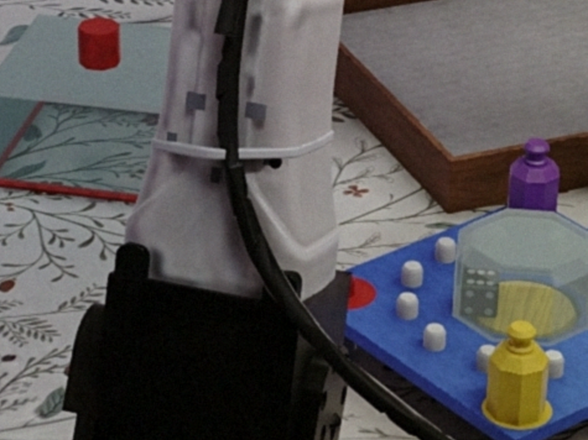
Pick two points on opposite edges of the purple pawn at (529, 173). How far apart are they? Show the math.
Real span ≈ 2.2 cm
Edge pixels: (510, 172), (559, 176)
Apparent span = √((559 − 510)² + (176 − 172)²) = 49 px
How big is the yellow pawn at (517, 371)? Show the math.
Real span ≈ 4.2 cm
Edge pixels: (513, 425), (522, 321)
Apparent span = √((522 − 513)² + (425 − 321)²) = 104 px
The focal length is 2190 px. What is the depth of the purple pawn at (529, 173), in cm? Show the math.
Distance = focal length × real span ÷ apparent span = 2190 × 2.2 ÷ 49 = 98.3 cm
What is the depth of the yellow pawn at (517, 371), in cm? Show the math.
Distance = focal length × real span ÷ apparent span = 2190 × 4.2 ÷ 104 = 88.4 cm
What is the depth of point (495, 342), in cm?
92.4
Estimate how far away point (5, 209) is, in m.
1.09
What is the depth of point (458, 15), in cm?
126.8
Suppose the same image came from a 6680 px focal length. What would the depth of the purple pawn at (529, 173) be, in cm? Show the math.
Distance = focal length × real span ÷ apparent span = 6680 × 2.2 ÷ 49 = 299.9 cm
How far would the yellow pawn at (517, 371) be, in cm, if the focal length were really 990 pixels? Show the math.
Distance = focal length × real span ÷ apparent span = 990 × 4.2 ÷ 104 = 40.0 cm
